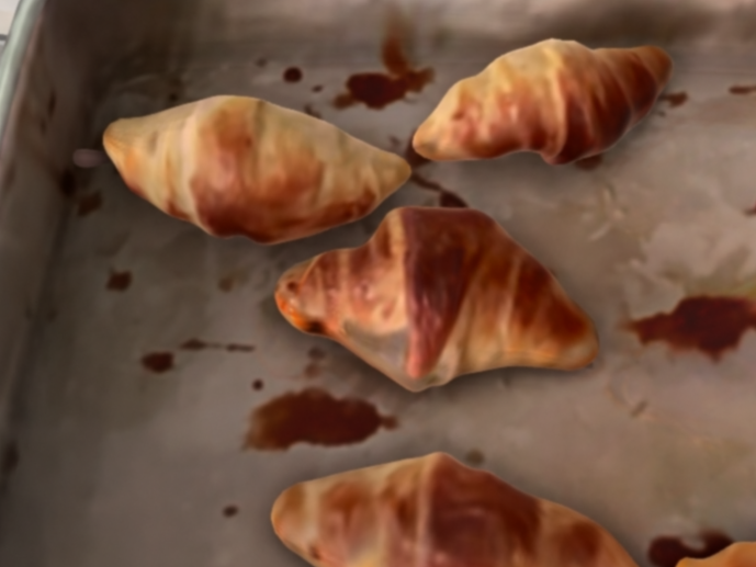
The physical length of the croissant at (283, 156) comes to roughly three inches.
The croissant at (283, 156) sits ten inches from the camera.
